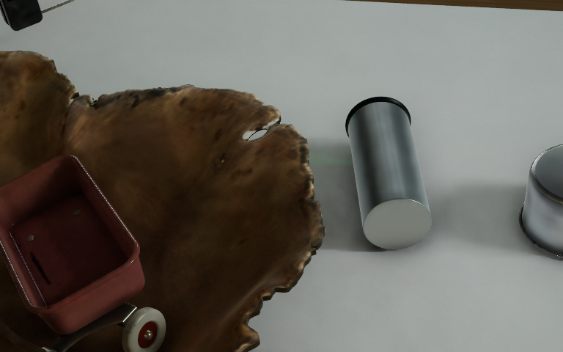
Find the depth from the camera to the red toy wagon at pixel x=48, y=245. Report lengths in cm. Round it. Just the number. 42
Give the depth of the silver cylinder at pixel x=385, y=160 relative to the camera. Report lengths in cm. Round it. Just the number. 45
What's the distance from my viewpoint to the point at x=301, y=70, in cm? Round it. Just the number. 58
